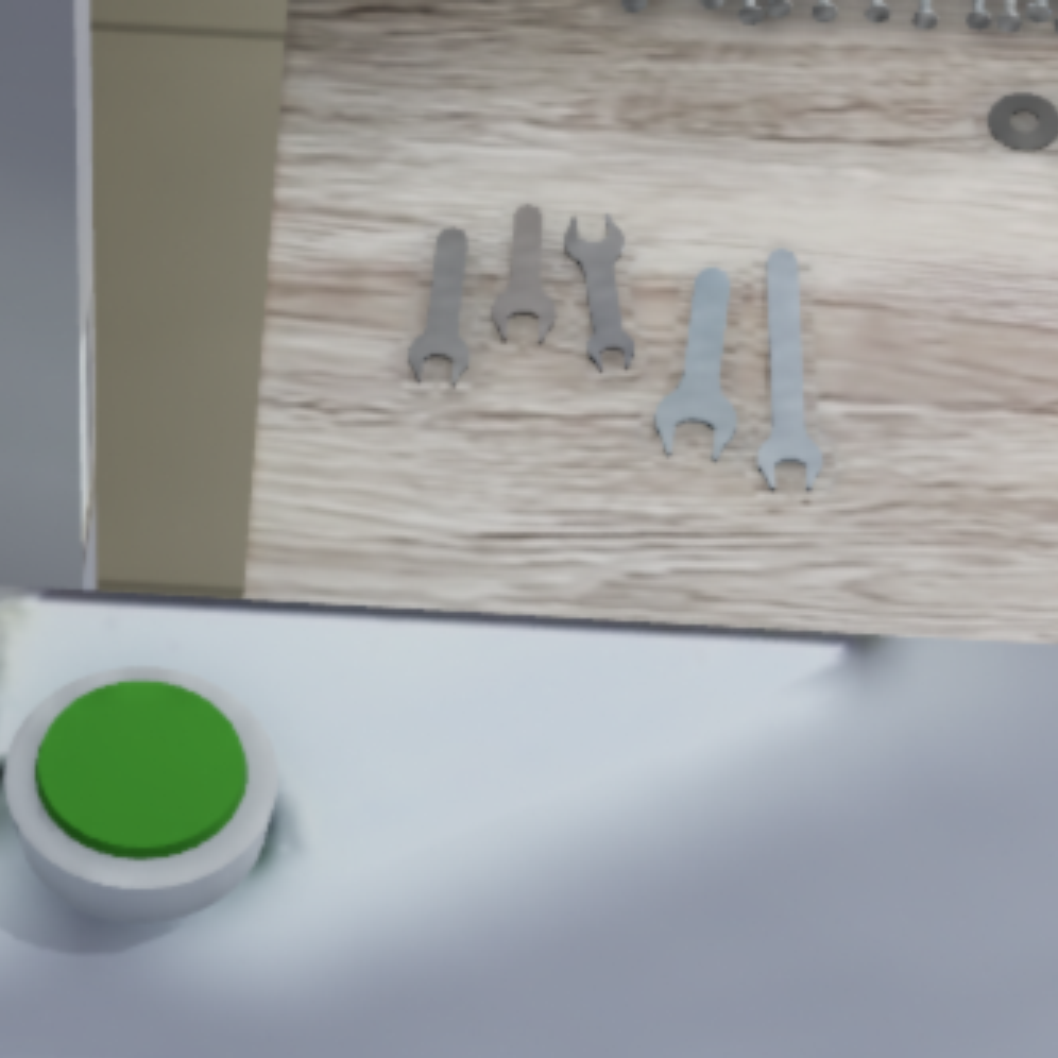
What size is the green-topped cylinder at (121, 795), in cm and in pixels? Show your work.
Physical size ≈ 7.1 cm
Edges: (6, 795), (277, 795)
Size in pixels = 277 − 6 = 271 px
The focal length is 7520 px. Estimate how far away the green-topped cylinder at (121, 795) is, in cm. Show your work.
Distance = focal length × physical size / size in pixels = 7520 × 7.1 / 271 = 197.0 cm
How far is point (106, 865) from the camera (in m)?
1.957
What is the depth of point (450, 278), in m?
2.198
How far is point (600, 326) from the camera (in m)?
2.188
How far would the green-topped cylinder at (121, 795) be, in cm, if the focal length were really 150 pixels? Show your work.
Distance = focal length × physical size / size in pixels = 150 × 7.1 / 271 = 3.9 cm
